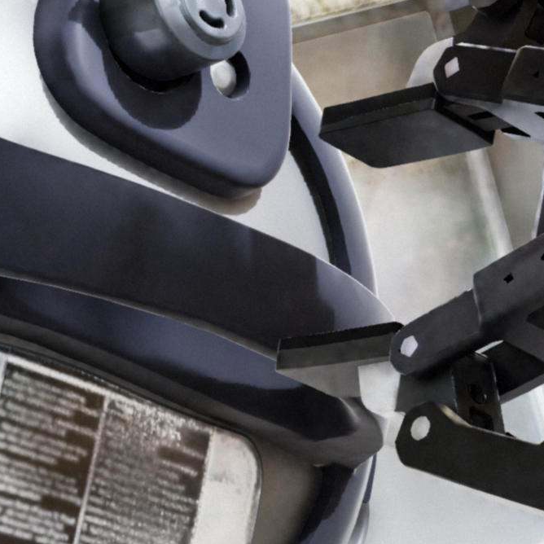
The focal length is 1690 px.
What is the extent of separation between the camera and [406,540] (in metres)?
1.08

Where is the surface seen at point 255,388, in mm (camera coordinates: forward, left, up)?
(458, 5, -32)

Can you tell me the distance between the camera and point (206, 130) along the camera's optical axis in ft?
1.51

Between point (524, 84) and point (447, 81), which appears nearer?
point (524, 84)

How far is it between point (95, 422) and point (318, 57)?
0.67 meters

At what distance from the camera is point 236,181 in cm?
46.6

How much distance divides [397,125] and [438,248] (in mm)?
752

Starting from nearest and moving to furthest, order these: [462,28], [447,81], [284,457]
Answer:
[447,81] < [284,457] < [462,28]

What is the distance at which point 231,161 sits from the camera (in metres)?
0.46

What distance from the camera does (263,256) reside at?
0.41 meters

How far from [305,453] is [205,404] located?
1.74 inches

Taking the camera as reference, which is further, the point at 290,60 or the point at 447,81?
the point at 290,60

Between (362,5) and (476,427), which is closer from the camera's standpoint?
(476,427)

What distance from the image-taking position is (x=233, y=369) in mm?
453

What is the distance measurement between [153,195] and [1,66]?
2.66 inches

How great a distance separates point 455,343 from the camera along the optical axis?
0.34m

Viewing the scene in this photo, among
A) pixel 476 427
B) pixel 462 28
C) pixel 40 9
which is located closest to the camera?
pixel 476 427

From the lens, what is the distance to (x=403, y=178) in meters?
1.12

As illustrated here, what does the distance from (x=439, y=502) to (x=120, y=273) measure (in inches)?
29.30

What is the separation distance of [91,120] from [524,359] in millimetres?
146

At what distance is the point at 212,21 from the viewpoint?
17.32 inches

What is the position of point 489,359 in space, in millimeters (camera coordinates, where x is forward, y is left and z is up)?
(358, -46, -19)

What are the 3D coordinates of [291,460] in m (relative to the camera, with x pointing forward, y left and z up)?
(0.484, -0.005, -0.054)
